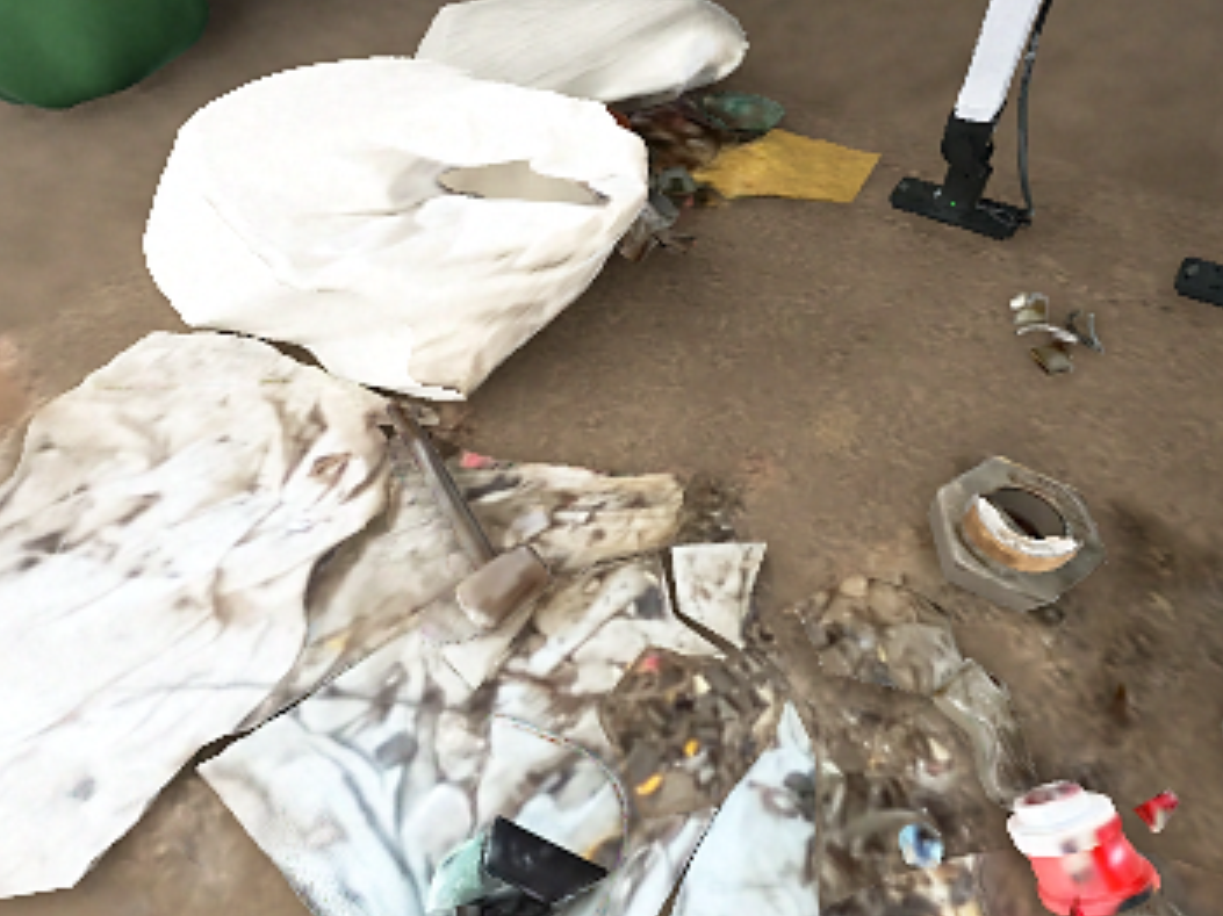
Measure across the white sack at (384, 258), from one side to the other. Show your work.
Physical size: about 47.8 cm
Edge pixels: (354, 382), (434, 63)
Size in the image = sqrt((434 - 354)^2 + (382 - 63)^2) = 329 px
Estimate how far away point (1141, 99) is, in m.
1.094
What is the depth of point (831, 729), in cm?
55.8
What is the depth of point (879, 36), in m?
1.295
